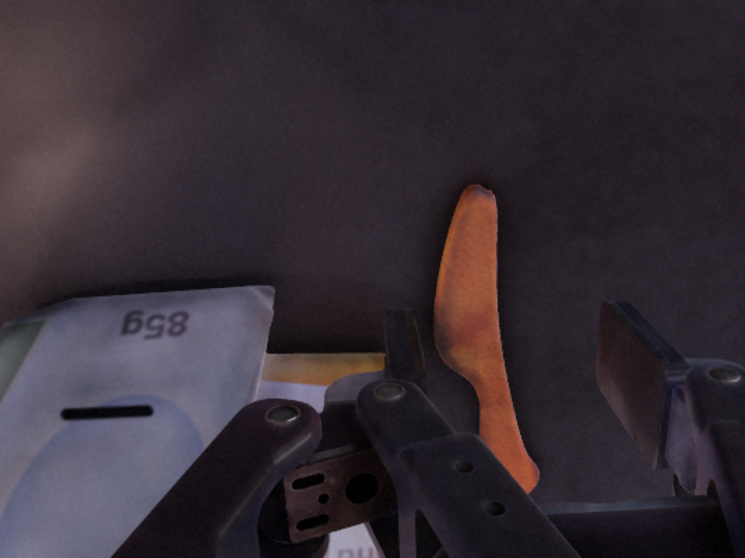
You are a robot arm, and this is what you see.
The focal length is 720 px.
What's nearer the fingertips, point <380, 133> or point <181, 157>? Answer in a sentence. The jaws are nearer to one of point <380, 133> and point <181, 157>, namely point <380, 133>.
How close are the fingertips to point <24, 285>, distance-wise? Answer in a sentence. From the end effector fingertips to point <24, 285> it is 157 millimetres.
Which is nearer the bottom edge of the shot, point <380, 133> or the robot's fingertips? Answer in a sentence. The robot's fingertips are nearer the bottom of the shot than point <380, 133>.
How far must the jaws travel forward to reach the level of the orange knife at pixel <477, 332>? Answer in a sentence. Along the gripper's pointing direction, the orange knife lies ahead of the fingertips by 67 millimetres.
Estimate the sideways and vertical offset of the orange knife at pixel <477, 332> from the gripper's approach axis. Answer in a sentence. To center the orange knife at pixel <477, 332> on the tool axis, the gripper moves 6 millimetres to the right and 29 millimetres down.
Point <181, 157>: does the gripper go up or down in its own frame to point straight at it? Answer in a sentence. In gripper coordinates, pointing straight at point <181, 157> requires the gripper to move up.
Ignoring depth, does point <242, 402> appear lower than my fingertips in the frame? Yes.
